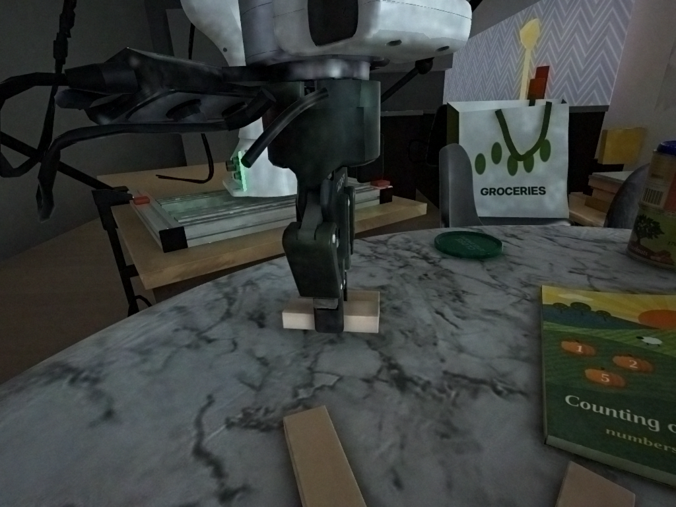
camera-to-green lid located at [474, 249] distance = 44.7 cm
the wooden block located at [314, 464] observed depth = 17.0 cm
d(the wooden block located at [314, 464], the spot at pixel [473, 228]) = 45.7 cm
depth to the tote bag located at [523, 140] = 138.2 cm
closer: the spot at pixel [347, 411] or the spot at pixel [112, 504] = the spot at pixel [112, 504]
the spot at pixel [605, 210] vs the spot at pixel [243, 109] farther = the spot at pixel [605, 210]
